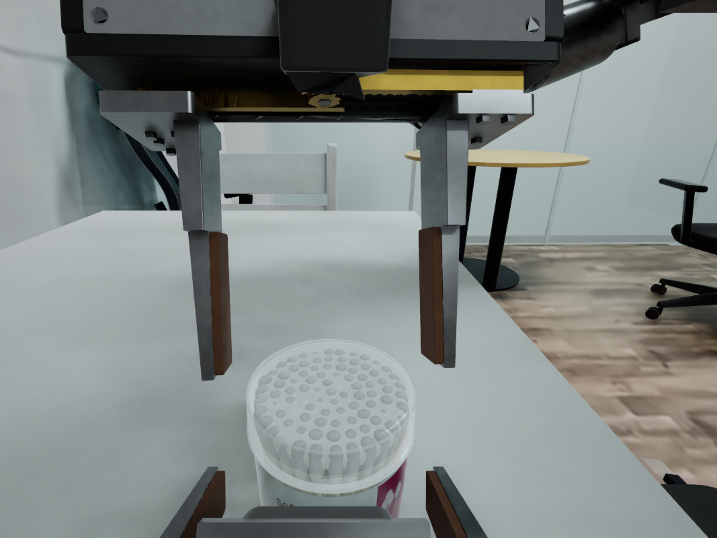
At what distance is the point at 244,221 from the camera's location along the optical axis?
0.629 m

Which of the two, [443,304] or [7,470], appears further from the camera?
[7,470]

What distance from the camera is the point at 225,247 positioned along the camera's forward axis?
12.4 centimetres

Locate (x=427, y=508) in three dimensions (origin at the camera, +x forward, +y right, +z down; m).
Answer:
(0.137, 0.025, 0.087)

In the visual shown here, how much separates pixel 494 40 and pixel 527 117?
25 mm

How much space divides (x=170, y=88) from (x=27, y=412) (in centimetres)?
21.7

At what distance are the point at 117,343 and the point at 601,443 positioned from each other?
1.073 ft

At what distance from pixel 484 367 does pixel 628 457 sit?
8.8cm

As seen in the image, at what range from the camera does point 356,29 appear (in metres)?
0.077

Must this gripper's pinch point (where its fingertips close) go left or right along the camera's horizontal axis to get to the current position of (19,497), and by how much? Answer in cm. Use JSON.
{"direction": "left", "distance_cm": 14.4}

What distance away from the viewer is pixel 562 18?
0.375 feet

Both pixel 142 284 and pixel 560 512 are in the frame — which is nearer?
pixel 560 512

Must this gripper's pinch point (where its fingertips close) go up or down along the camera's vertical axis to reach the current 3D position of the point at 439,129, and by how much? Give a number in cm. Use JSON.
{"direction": "up", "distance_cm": 12.8}

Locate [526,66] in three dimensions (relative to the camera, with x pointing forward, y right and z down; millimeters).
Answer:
(116, 50, -61)

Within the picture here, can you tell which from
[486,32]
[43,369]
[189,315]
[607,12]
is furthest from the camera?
[607,12]

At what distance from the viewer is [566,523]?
0.166m

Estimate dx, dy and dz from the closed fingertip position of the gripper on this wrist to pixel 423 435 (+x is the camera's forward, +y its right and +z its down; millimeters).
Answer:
(70, 47, 10)

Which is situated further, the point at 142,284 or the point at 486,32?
the point at 142,284

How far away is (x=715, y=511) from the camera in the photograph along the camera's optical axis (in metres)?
0.649

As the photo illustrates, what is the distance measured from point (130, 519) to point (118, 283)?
0.949 feet

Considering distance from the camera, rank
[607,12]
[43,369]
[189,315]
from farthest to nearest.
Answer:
[607,12] > [189,315] > [43,369]

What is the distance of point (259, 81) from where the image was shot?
0.118 meters

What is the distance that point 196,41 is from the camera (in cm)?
9.8

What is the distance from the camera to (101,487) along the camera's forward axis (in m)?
0.166

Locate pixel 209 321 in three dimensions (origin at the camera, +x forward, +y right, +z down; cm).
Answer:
(11.4, -4.7, 1.7)

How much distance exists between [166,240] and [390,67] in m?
0.500

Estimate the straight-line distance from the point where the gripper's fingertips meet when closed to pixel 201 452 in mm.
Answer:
87
